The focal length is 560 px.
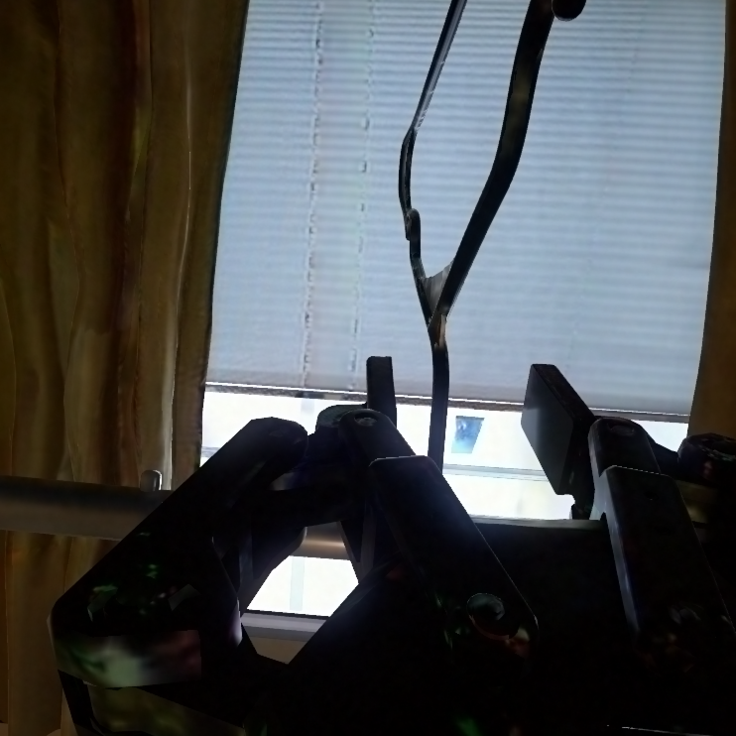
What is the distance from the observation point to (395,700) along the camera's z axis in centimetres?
6.6

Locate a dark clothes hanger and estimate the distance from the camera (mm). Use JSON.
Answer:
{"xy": [569, 4], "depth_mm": 102}

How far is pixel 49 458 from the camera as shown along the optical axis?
986 millimetres

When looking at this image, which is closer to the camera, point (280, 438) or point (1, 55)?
point (280, 438)

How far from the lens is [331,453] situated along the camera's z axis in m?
0.119

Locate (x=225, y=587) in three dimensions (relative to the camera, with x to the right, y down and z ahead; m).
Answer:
(-0.020, 0.030, 0.078)

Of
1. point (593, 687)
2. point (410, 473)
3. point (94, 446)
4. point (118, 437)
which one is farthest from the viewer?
point (118, 437)

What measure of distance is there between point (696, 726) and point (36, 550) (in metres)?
1.154

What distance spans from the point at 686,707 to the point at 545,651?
0.054 ft

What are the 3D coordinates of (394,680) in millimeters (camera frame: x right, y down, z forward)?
(3, 38, 68)

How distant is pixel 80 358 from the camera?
0.907m

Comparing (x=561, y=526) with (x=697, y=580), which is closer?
(x=697, y=580)

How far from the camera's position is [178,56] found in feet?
2.979

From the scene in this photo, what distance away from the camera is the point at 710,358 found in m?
0.980

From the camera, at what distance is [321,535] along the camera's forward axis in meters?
0.225

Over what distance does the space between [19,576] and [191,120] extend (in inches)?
32.90

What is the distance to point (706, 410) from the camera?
0.999 m
